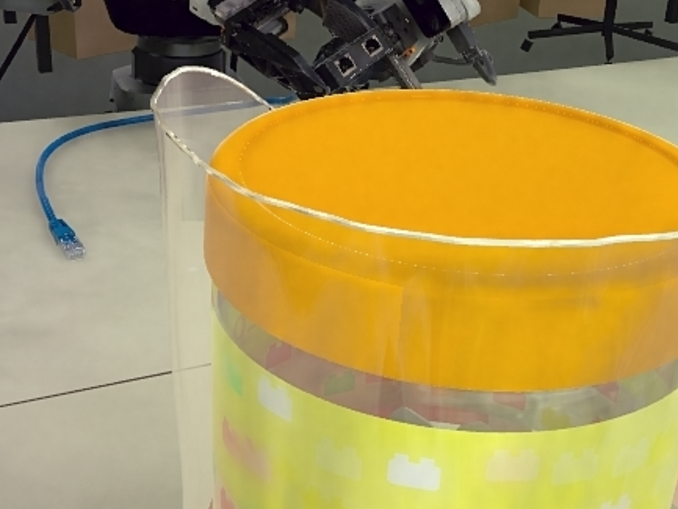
Where along the depth axis is the small black box @ [328, 69], counting from the camera? -> 27.7in.
Where along the depth axis is the blue ethernet cable plug @ [64, 241], counting from the camera? -> 26.9in.
Where along the depth axis is the spot at [411, 144], counting from the camera? -> 12.2in.
Where along the depth axis is the spot at [177, 8], counting from the camera? -> 41.1in.
Where along the depth axis is the spot at [52, 321], counting from the camera? -> 24.0in.
Where along the depth axis is the spot at [163, 503], counting from the camera? -> 18.8in.
Work out how far the spot at [645, 240] is from the camera's viewpoint. -> 8.7in.
